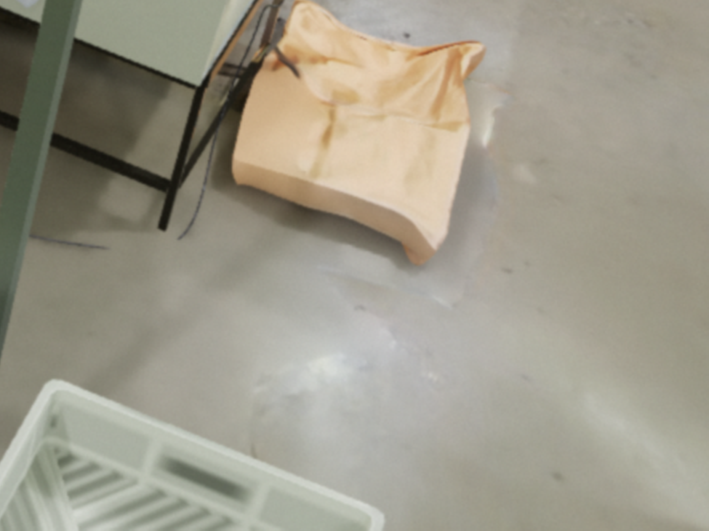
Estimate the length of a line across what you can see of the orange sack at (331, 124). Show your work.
Actual size ≈ 46.6 cm
Endpoints: (246, 103), (463, 157)
Apparent size = √((463 - 246)² + (157 - 103)²) = 224 px
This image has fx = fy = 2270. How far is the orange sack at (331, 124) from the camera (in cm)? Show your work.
Distance from the camera = focal length × actual size / apparent size = 2270 × 46.6 / 224 = 472.2 cm
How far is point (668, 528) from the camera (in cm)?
417.2
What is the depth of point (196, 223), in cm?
457.9
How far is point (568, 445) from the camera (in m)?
4.29
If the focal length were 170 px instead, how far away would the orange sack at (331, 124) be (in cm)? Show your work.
Distance from the camera = focal length × actual size / apparent size = 170 × 46.6 / 224 = 35.4 cm
